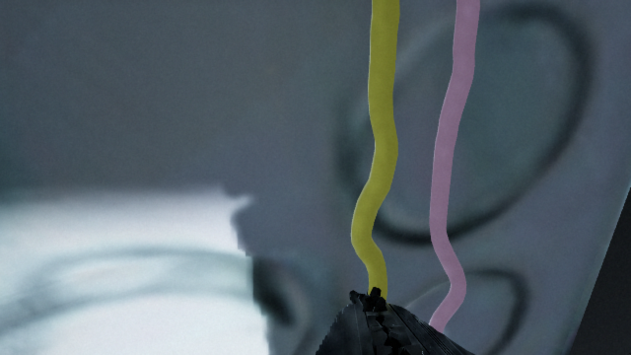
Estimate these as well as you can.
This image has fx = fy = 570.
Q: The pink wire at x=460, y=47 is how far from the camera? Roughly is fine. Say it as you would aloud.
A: three inches
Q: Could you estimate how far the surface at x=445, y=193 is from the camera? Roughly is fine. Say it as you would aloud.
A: four inches
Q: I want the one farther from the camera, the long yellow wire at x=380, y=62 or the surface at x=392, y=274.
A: the surface at x=392, y=274
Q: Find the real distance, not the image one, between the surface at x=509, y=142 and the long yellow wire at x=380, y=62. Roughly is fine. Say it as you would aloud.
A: two inches
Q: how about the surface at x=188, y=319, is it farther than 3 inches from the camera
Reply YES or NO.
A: YES
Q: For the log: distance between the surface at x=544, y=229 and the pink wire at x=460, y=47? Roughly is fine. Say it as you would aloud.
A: two inches
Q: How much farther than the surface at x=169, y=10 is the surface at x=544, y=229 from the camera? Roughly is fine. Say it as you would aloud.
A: two inches
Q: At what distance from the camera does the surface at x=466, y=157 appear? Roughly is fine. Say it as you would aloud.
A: four inches
